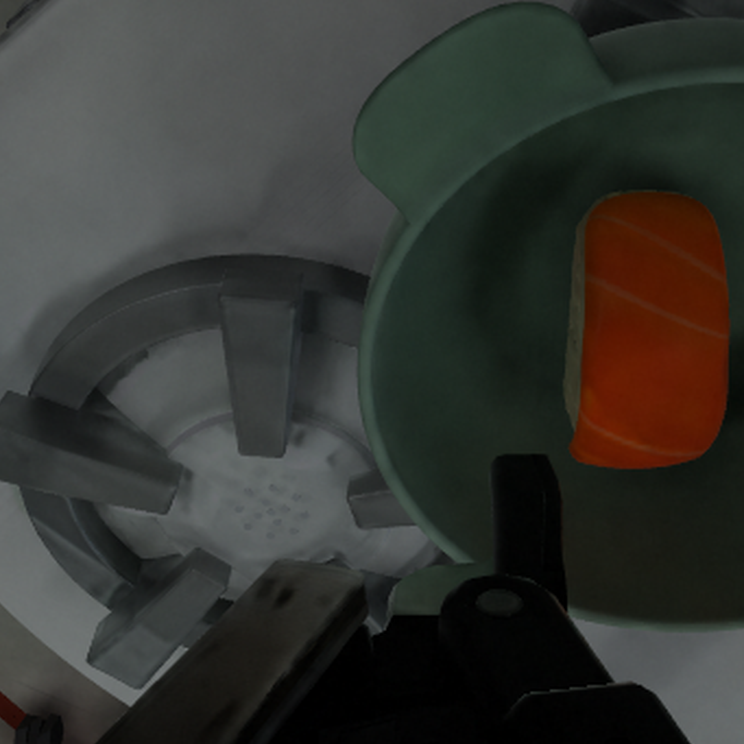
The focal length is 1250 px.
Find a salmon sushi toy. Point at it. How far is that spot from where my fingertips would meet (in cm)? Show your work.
Where the fingertips would meet: pixel (696, 509), depth ≈ 16.9 cm
Salmon sushi toy: pixel (651, 300), depth ≈ 22.4 cm
Ahead = object depth - fingertip depth = 22.4 - 16.9 = 5.5 cm
Right of the fingertips ≈ 0.5 cm
Down from the fingertips ≈ -2.6 cm
Distance = √(ahead² + right² + down²) = √(5.5² + 0.5² + (-2.6)²) = 6.1 cm
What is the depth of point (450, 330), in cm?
25.6
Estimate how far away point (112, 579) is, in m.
0.340
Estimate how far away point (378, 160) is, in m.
0.193
